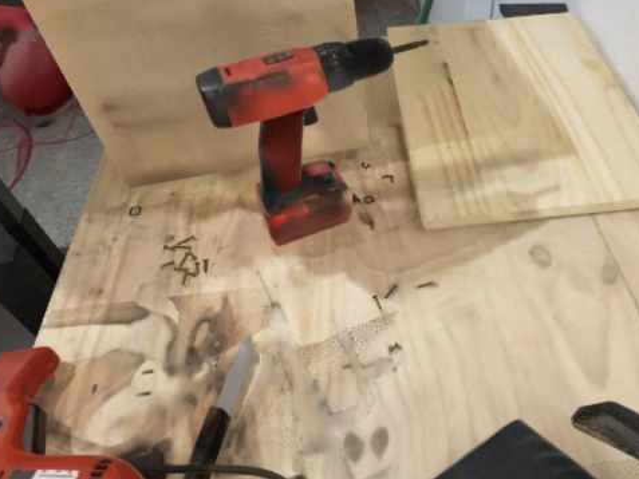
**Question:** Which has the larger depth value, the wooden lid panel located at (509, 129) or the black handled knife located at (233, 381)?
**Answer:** the wooden lid panel

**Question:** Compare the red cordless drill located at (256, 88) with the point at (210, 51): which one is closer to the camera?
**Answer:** the red cordless drill located at (256, 88)

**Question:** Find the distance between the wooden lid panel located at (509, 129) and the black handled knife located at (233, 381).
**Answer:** 19.8 inches

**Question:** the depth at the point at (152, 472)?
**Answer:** 20.1 inches

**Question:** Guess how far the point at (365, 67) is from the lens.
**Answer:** 21.6 inches

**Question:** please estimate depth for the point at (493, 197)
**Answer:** 26.2 inches

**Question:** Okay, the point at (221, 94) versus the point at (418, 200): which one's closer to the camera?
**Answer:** the point at (221, 94)

